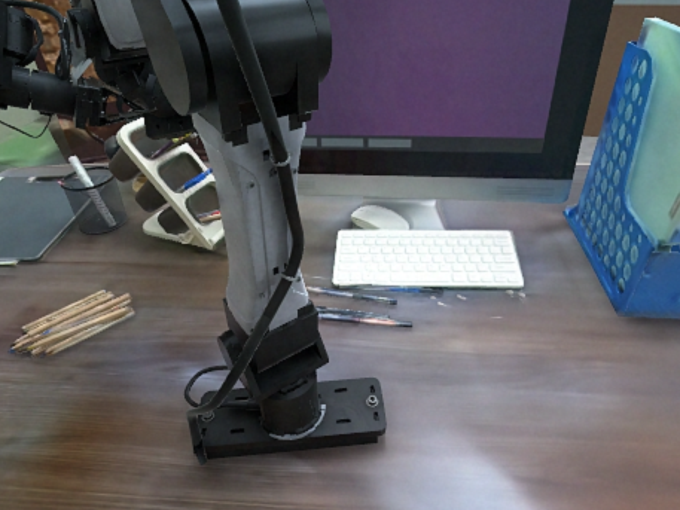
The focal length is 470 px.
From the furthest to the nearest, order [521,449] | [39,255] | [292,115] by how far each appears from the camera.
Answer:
[39,255] > [521,449] > [292,115]

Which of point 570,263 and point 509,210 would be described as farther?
point 509,210

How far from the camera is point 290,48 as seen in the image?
26.6 cm

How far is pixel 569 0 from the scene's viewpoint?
0.61m

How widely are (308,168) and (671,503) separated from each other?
2.079 ft

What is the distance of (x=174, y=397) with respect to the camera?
1.829 feet

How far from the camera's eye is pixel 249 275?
0.37 meters

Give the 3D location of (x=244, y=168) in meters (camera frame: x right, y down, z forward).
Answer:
(-0.060, -0.055, 0.298)

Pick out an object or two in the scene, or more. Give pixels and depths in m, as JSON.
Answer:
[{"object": "white keyboard", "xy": [356, 262], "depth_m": 0.733}, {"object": "colouring pencil", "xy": [75, 338], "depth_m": 0.633}, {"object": "green folder", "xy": [664, 188], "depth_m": 0.562}, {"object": "black mesh pencil cup", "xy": [98, 204], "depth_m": 0.833}]

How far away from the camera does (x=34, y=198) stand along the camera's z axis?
964 mm

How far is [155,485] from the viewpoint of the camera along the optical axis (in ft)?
1.54

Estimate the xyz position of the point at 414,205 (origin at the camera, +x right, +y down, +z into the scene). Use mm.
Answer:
(142, -93, 883)

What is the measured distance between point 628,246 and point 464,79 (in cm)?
33.3

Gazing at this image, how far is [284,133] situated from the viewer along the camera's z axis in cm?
30.0

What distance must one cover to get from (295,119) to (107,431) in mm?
429

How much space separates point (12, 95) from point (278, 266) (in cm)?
54.8

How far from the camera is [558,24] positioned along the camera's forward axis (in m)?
0.63

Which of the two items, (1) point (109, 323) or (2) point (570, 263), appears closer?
(1) point (109, 323)
